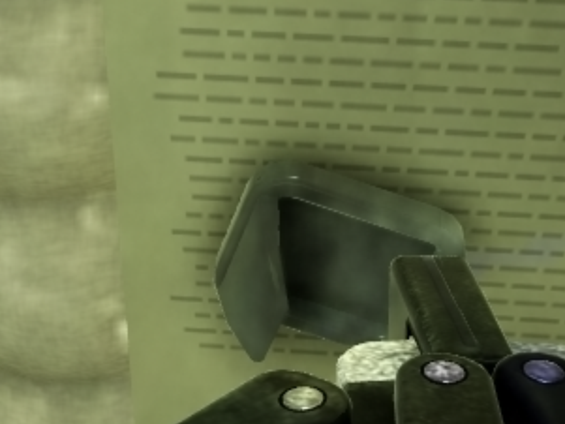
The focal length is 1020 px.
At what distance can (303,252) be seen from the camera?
0.238 meters

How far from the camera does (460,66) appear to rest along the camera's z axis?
210mm

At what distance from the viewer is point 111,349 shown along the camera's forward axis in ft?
1.052

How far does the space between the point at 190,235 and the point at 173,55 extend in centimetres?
4.8

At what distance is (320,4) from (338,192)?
4.1cm

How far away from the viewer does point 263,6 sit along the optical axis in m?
0.204

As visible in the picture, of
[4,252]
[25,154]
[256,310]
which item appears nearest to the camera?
[256,310]

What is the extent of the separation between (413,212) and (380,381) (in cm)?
9.3

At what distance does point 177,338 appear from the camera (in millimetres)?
261

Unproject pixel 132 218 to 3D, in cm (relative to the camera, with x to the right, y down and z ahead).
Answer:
(-3.5, 0.2, 23.8)

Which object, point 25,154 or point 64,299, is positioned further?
point 64,299

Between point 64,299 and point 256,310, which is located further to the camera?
point 64,299

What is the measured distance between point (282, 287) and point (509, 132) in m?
0.059

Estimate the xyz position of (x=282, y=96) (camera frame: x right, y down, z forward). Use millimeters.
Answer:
(0, -25, 216)

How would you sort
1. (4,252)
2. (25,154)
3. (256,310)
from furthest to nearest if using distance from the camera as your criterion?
1. (4,252)
2. (25,154)
3. (256,310)

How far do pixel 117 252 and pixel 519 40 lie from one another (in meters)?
0.144

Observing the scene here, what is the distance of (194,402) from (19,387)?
9.0 centimetres

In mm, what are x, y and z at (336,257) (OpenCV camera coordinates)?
(13, 11, 239)

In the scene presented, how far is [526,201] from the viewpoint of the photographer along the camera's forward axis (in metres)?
0.230

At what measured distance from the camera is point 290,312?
0.796 feet

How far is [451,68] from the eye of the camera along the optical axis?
0.211 meters

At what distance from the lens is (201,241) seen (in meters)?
0.241
